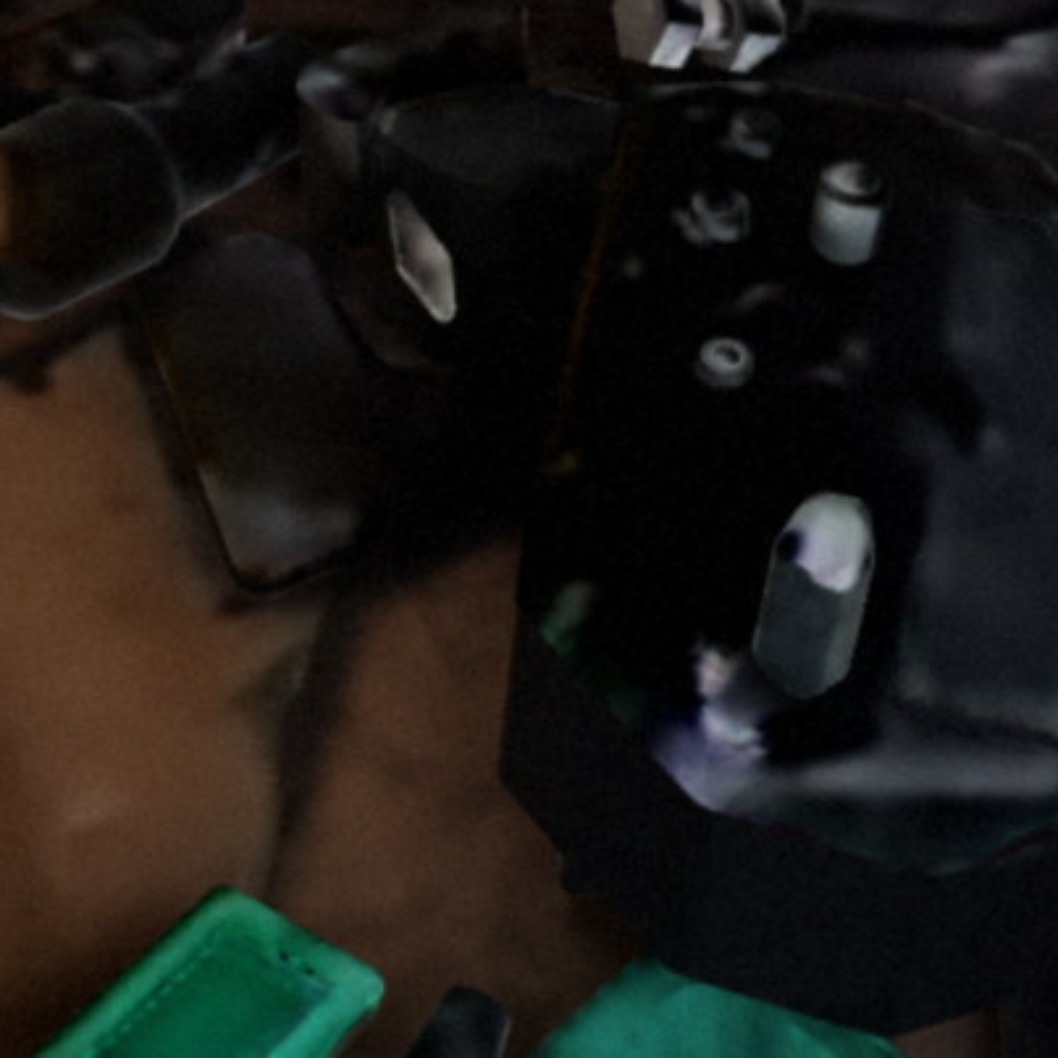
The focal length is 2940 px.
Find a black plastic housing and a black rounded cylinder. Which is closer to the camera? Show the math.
Black plastic housing: at (954, 571), depth ≈ 31.2 cm
Black rounded cylinder: at (72, 171), depth ≈ 41.3 cm
Depths: 31.2 < 41.3
Answer: black plastic housing
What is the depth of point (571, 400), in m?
0.319
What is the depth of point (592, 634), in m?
0.300
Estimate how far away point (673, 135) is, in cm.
35.3
